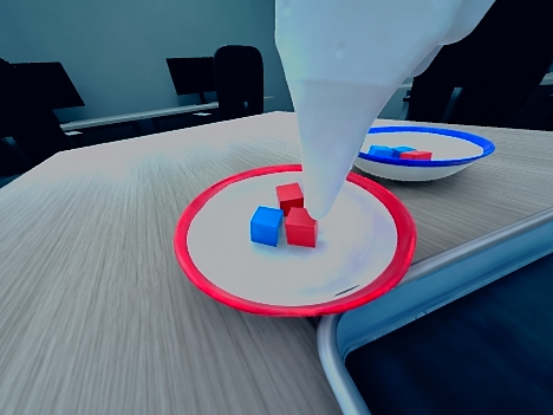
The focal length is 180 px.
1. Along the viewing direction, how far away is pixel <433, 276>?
8.4 cm
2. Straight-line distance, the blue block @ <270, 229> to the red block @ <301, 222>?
2.2 cm
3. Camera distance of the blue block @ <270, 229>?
12.0 cm
